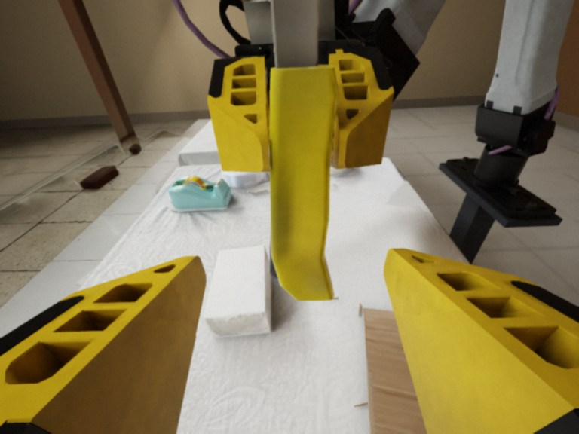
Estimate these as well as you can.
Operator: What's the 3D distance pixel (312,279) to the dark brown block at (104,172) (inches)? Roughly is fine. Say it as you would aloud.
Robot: Seventy inches.
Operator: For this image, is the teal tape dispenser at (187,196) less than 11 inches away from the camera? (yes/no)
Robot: No.
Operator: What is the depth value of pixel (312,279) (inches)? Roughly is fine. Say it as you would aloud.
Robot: Six inches.
